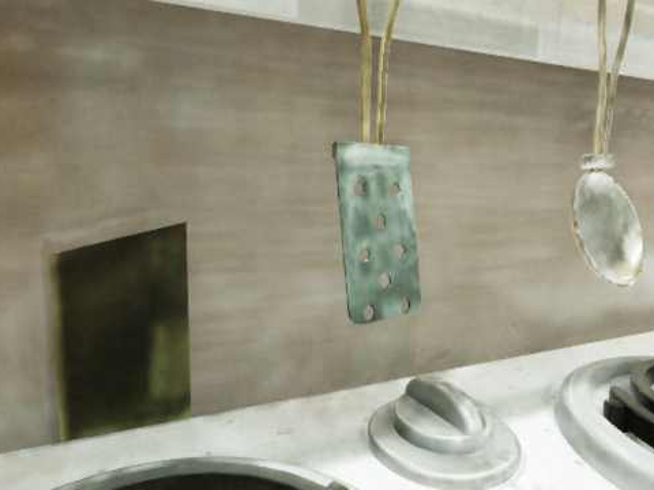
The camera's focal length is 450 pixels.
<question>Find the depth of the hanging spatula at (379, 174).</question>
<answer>12.7 centimetres</answer>
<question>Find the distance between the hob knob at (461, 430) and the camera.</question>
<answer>14.5 centimetres</answer>
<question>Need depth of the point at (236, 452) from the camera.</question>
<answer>15.1 centimetres</answer>
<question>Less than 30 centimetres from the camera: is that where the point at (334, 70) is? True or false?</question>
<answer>True</answer>
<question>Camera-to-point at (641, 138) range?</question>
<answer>26.2 centimetres</answer>
